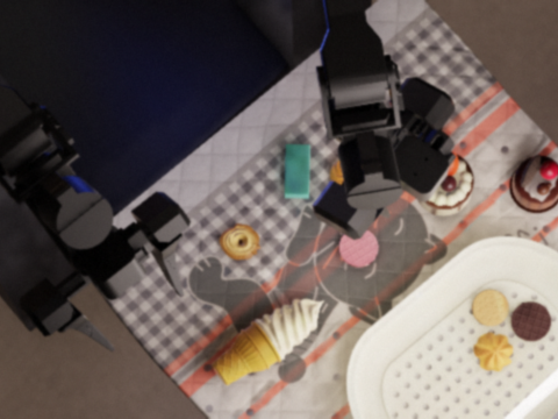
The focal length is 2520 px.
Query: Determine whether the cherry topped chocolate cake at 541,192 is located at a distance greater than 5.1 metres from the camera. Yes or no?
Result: No.
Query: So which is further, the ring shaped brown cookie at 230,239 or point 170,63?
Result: Point 170,63.
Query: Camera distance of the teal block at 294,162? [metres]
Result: About 2.87 metres.
